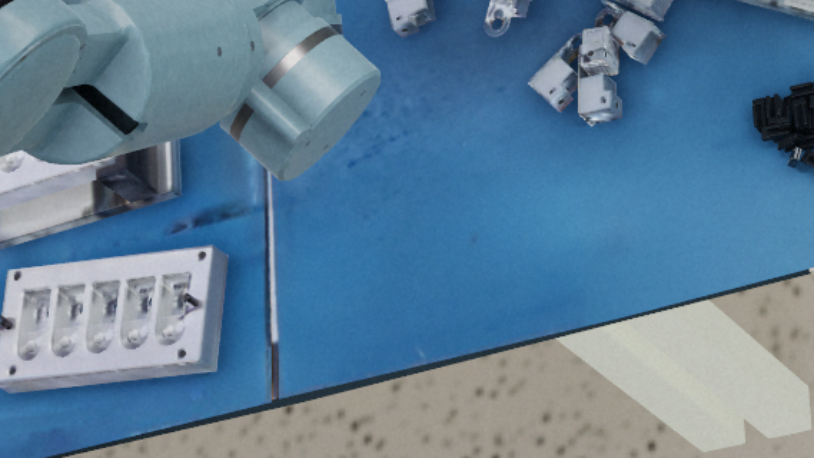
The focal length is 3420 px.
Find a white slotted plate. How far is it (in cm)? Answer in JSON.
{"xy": [35, 367], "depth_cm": 213.3}
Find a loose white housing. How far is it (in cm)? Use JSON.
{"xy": [604, 46], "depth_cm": 206.2}
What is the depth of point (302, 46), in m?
1.682
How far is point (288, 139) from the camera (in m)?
1.660
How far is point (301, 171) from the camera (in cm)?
172.0
